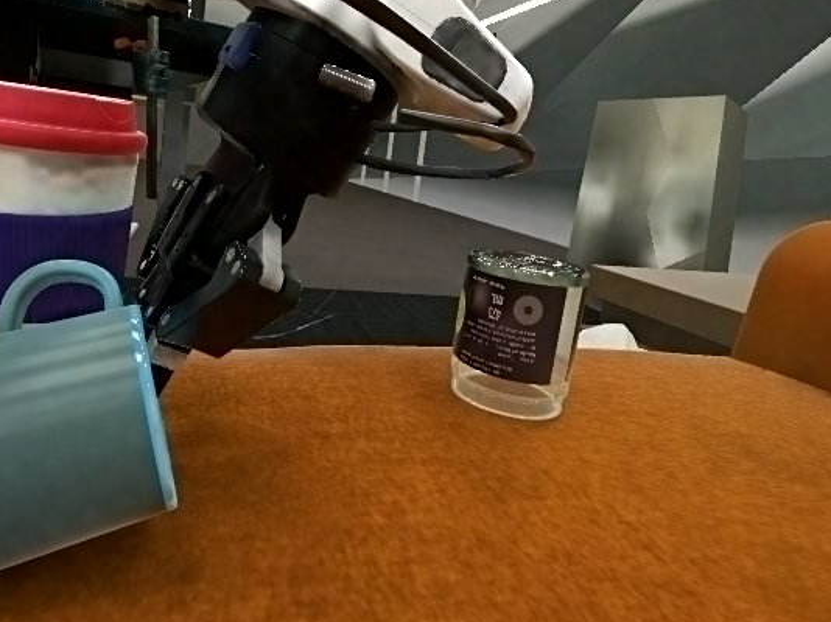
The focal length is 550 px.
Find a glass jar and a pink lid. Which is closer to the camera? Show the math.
Glass jar: at (515, 335), depth: about 36.1 cm
Pink lid: at (59, 117), depth: about 27.0 cm
Comparison: 27.0 < 36.1
Closer: pink lid
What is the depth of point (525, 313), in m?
0.358
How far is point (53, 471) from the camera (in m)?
0.174
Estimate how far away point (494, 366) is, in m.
0.368
